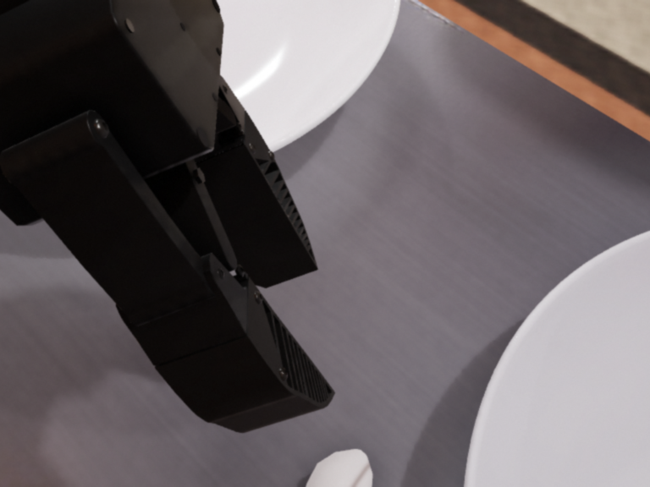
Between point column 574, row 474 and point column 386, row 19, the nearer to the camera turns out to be point column 574, row 474.
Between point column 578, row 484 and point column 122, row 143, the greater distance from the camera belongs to point column 578, row 484.
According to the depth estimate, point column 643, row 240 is 35.2 centimetres from the camera.
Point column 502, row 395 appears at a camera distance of 31.3 centimetres.
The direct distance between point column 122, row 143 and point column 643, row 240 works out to 25.9 centimetres.
